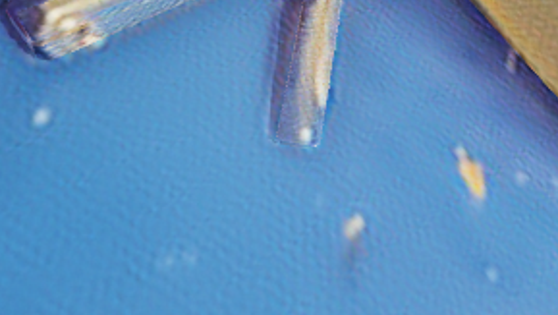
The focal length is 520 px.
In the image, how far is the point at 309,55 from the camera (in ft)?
0.338

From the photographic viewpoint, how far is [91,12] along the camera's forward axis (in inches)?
3.84

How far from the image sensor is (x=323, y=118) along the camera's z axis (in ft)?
0.326

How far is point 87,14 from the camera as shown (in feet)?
0.319

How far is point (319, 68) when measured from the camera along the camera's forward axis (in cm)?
10.2

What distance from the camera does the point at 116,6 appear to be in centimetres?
9.9

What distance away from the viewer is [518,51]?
0.114 metres
